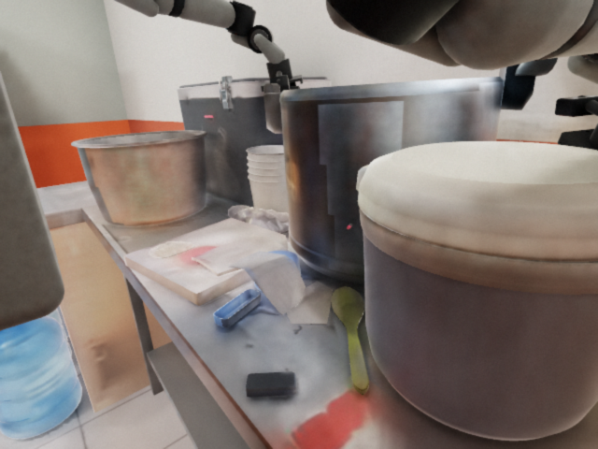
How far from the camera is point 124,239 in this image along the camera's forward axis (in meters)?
0.832

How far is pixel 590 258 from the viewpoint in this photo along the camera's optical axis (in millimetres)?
221

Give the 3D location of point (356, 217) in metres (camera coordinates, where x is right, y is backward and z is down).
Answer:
(0.089, -0.530, -0.011)

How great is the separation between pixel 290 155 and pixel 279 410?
1.296 feet

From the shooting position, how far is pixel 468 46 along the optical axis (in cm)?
19.5

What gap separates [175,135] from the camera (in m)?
1.133

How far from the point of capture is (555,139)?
0.751 m

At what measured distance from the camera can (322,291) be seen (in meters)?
0.567

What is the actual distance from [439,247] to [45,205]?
134.7 cm

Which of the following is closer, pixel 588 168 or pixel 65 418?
pixel 588 168

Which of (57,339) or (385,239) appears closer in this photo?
(385,239)

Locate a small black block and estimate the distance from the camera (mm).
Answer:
[288,385], 373 mm

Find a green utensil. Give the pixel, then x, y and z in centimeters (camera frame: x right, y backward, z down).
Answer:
(348, 305), at (7.5, -52.3, 12.3)

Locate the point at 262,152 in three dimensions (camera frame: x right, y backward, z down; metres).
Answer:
(-0.101, -0.941, -0.198)

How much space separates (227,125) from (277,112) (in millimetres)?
365

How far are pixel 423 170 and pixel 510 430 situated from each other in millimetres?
231

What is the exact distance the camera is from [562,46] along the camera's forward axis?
223mm

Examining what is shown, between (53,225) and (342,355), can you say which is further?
(53,225)

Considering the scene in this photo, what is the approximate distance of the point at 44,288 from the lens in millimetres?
290
